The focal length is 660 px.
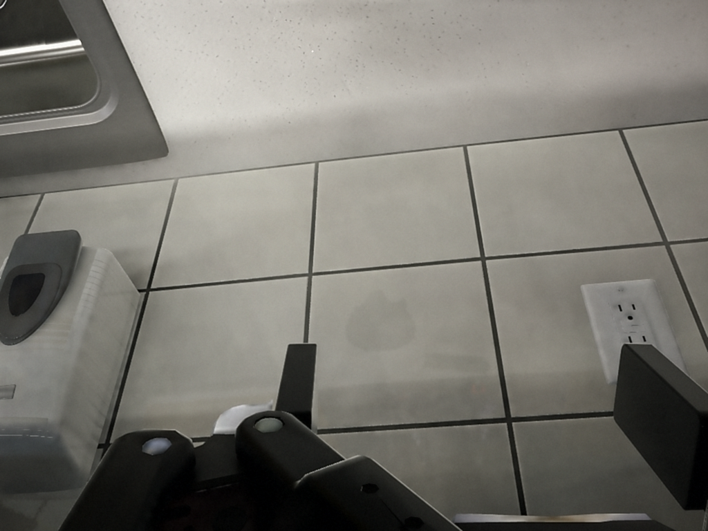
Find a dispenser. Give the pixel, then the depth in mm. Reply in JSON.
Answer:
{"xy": [41, 254], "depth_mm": 704}

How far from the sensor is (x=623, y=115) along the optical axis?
84.6 cm

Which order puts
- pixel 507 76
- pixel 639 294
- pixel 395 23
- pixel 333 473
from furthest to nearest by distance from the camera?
1. pixel 507 76
2. pixel 395 23
3. pixel 639 294
4. pixel 333 473

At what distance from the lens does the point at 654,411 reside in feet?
0.469

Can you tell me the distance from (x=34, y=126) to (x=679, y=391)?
0.900 meters

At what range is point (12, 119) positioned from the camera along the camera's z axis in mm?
861

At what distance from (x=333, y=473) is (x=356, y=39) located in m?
0.733

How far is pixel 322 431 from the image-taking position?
0.645m

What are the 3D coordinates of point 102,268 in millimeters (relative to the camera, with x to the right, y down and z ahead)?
(-275, 3, 718)

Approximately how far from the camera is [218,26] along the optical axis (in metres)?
0.754

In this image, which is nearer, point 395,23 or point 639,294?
point 639,294

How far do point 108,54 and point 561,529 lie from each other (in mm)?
805

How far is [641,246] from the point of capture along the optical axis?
733 mm

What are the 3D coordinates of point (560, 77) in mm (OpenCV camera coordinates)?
(253, -230, 804)

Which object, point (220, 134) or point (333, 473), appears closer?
point (333, 473)

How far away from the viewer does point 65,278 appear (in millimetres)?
688

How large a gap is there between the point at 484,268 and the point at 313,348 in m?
0.611

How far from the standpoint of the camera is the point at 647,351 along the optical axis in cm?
15.4
